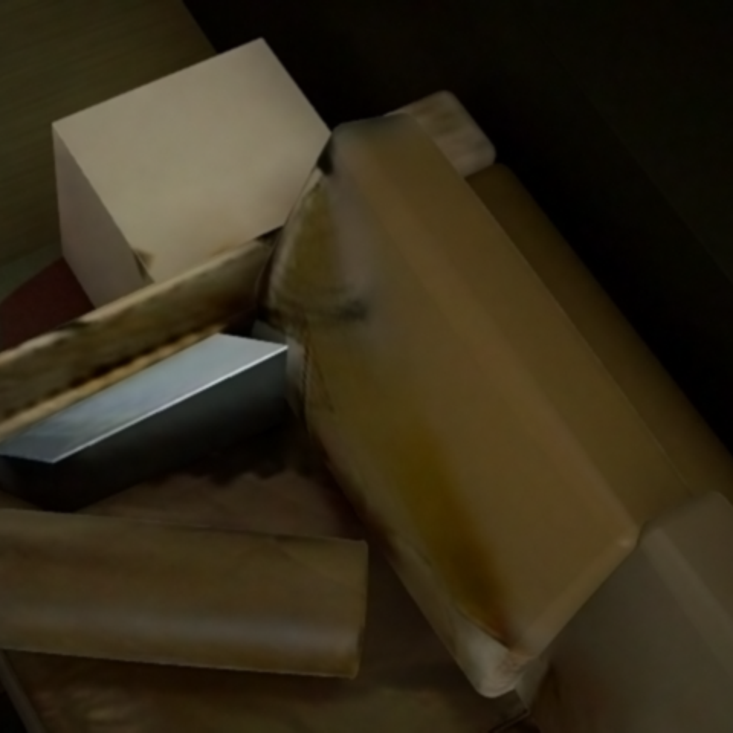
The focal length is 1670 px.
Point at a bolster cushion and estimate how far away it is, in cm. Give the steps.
Location: (41, 581)
Edge pixels: (159, 662), (171, 522)
Size in the image = √((171 - 159)² + (662 - 522)²) = 141 px
Physical size ≈ 17.1 cm
Distance = focal length × physical size / size in the image = 1670 × 17.1 / 141 = 202.5 cm
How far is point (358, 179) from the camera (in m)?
2.026
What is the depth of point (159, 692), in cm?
210.8
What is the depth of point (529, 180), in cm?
226.3
